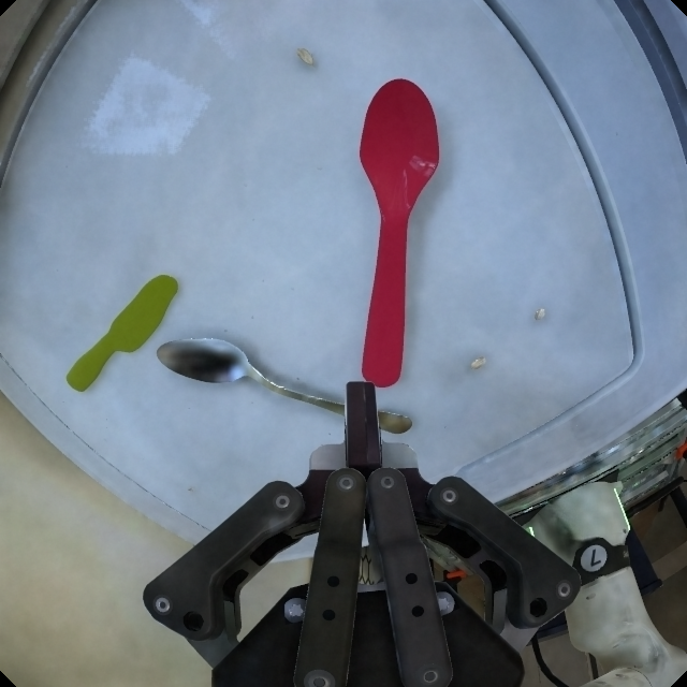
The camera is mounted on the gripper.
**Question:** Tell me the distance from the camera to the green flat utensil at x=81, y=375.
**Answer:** 20.4 cm.

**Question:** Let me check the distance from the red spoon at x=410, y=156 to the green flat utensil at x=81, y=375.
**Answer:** 27.6 cm.

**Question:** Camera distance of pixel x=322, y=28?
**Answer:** 9.7 cm.

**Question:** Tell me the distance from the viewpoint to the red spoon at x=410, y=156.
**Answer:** 12.5 cm.

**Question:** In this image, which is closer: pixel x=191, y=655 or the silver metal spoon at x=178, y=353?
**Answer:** The silver metal spoon at x=178, y=353.

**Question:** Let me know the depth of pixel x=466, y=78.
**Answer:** 10.8 cm.

